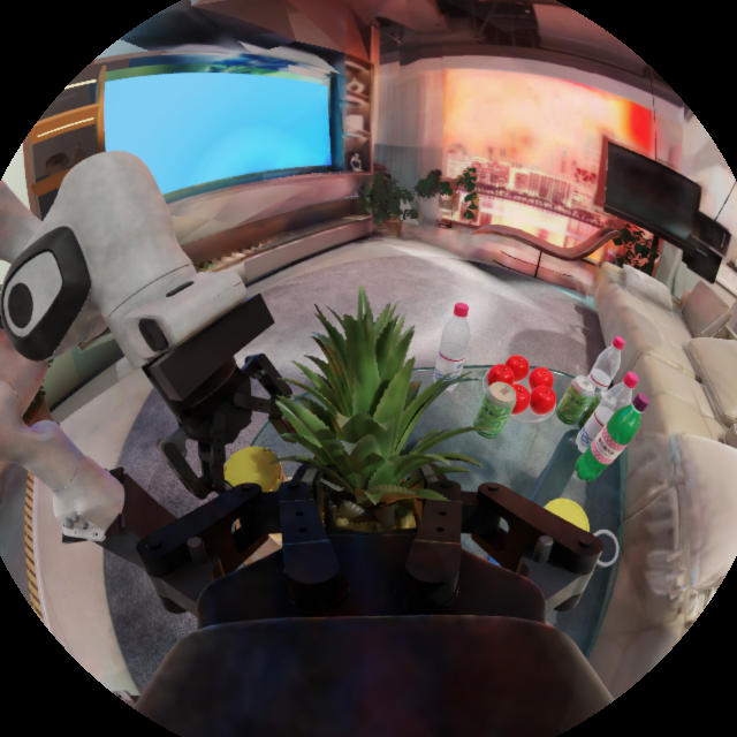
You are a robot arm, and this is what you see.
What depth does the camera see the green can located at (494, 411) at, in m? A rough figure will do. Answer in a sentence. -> Relative to the camera, the green can located at (494, 411) sits at a depth of 0.51 m.
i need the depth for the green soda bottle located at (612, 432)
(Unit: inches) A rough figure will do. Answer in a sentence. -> Measured from the camera, the green soda bottle located at (612, 432) is 15 in away.
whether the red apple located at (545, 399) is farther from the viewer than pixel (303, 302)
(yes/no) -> No
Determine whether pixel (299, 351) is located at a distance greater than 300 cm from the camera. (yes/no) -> No
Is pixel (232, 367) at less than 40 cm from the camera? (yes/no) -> Yes
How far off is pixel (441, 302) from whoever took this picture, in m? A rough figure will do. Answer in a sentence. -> The camera sees pixel (441, 302) at a depth of 1.92 m.
